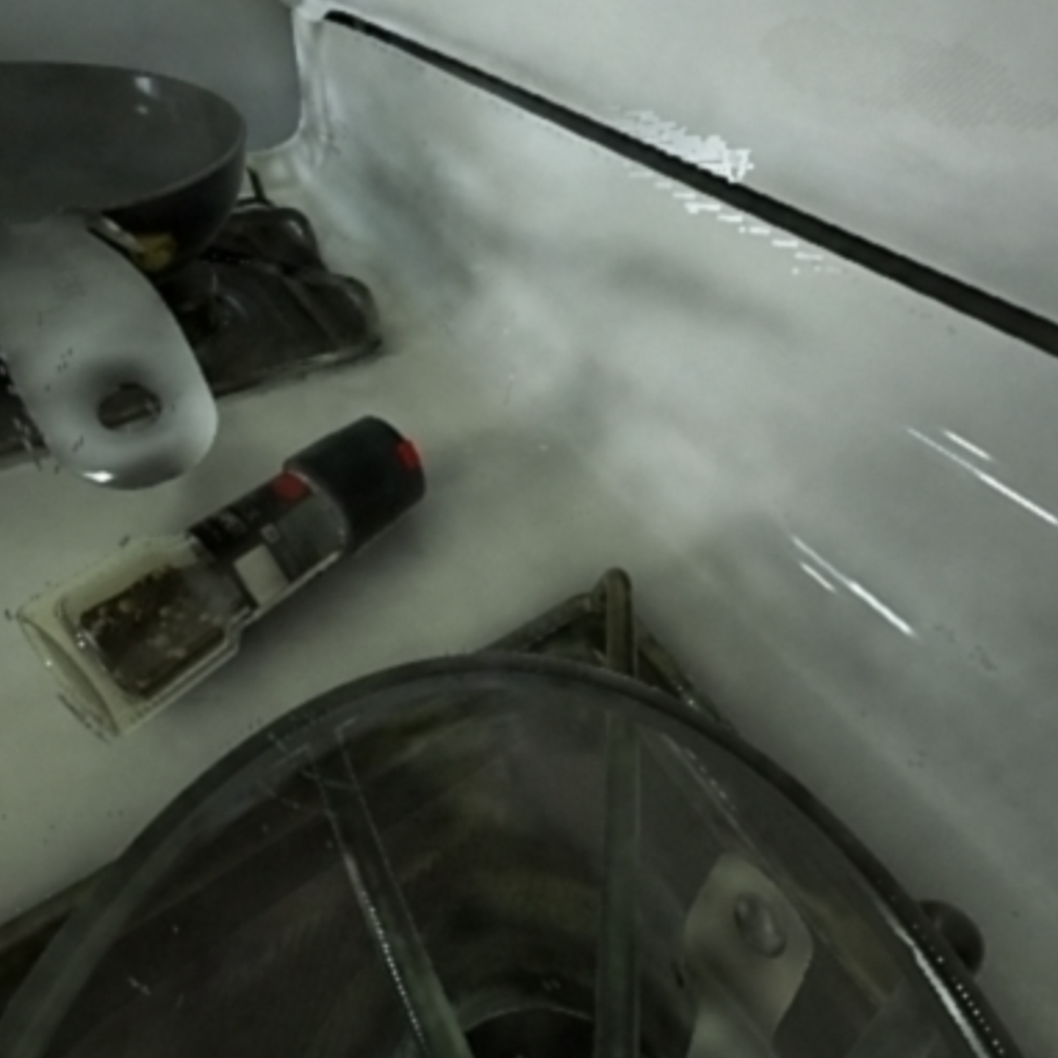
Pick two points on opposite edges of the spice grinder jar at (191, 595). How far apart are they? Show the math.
Physical span ≈ 4.1 cm
Opposite edges: (152, 535), (231, 655)
Span in the image = √((231 − 152)² + (655 − 535)²) = 144 px
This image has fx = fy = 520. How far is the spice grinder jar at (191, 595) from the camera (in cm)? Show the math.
Depth = focal length × physical span / span in the image = 520 × 4.1 / 144 = 14.8 cm
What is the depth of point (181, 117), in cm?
29.5
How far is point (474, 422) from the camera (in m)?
0.253
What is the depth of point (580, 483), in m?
0.230
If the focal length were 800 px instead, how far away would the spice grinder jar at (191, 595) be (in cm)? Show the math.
Depth = focal length × physical span / span in the image = 800 × 4.1 / 144 = 22.8 cm
